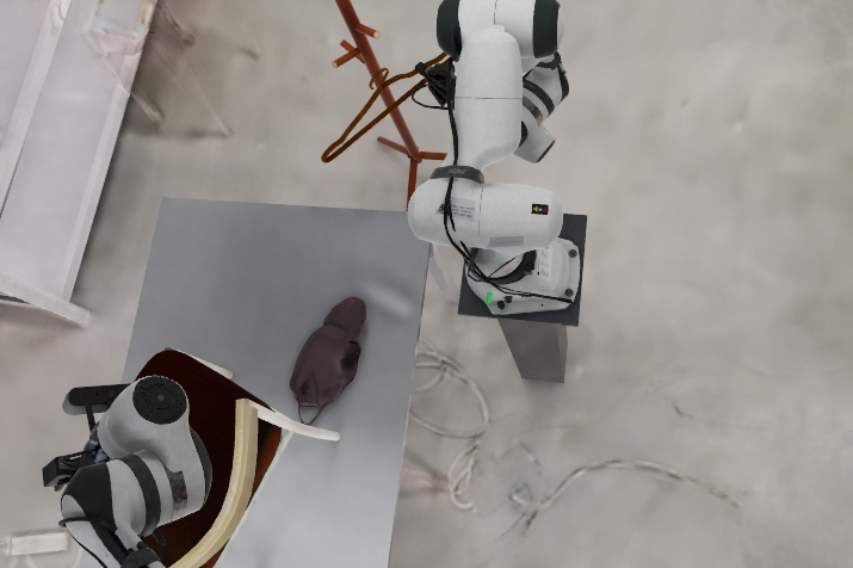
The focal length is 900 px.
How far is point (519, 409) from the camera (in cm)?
280.3
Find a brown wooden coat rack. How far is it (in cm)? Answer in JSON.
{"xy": [360, 31], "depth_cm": 211.4}
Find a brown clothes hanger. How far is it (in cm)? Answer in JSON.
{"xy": [365, 110], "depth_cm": 205.3}
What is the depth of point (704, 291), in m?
2.793
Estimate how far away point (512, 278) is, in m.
1.667
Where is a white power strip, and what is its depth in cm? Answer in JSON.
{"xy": [63, 537], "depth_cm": 296.8}
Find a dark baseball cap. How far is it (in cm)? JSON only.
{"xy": [329, 352], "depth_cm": 219.3}
